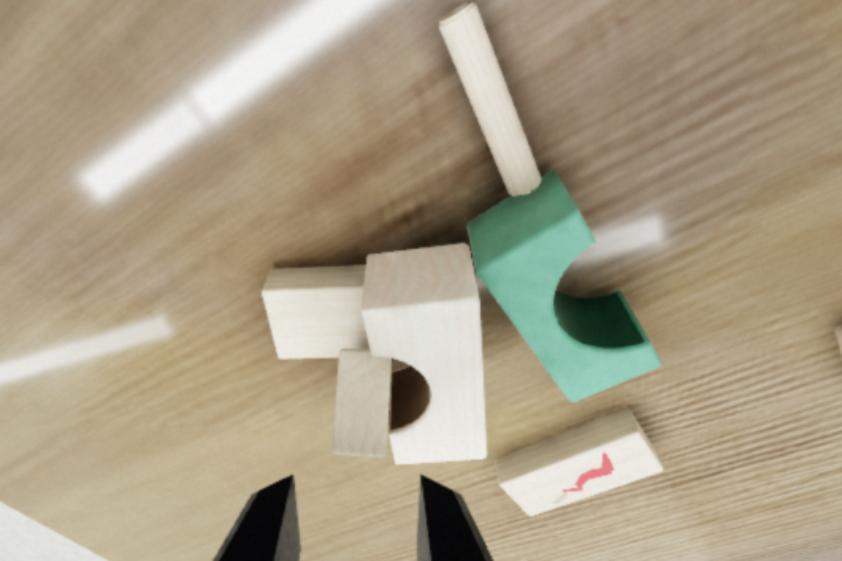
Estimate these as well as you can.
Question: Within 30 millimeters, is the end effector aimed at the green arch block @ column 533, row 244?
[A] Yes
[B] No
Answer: [B]

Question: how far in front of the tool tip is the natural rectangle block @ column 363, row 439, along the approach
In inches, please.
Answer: 0.6 inches

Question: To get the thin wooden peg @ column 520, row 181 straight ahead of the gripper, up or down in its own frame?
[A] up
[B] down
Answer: [A]

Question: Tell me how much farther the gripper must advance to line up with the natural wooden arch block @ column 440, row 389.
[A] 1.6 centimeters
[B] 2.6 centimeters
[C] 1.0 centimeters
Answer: [B]

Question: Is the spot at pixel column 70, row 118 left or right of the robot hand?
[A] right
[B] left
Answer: [B]

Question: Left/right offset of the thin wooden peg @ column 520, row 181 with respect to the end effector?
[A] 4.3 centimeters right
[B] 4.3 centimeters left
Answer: [A]

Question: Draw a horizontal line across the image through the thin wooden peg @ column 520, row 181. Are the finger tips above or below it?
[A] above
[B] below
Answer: [B]

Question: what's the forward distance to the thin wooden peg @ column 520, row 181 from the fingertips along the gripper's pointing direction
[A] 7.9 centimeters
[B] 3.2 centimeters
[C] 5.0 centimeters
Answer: [C]

